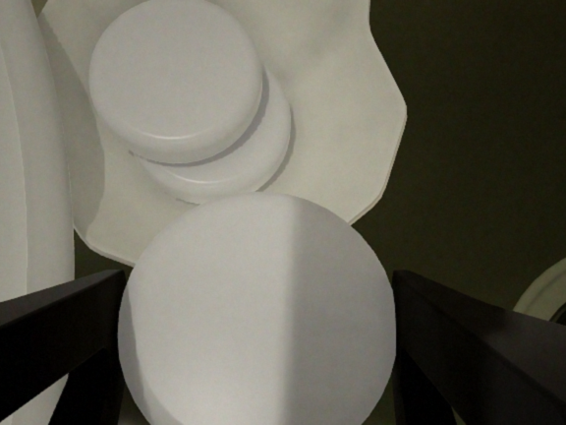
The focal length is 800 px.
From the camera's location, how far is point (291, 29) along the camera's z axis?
0.222m

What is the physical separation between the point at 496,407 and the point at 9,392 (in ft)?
0.160

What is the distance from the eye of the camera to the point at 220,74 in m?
0.200

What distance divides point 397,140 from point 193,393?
9.9cm

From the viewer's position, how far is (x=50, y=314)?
9.4 cm

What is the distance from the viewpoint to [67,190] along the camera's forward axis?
181 mm

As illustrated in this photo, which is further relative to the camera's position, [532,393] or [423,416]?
[423,416]

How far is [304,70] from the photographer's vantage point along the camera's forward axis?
0.225 meters

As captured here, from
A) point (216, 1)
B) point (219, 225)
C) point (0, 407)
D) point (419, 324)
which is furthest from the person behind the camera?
point (216, 1)

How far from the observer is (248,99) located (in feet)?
0.654

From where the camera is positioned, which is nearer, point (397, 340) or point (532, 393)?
point (532, 393)

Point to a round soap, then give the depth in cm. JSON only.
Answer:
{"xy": [211, 306], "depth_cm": 12.2}

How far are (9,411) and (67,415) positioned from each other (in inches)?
1.25

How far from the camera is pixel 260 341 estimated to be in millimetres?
120

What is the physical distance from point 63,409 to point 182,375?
1.7 centimetres

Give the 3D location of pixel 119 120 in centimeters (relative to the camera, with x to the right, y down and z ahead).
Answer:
(-4.0, -2.3, 19.7)

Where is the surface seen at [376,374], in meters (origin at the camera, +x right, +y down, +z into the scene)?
(0.014, 0.024, 0.119)

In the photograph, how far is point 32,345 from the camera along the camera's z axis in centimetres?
8.9
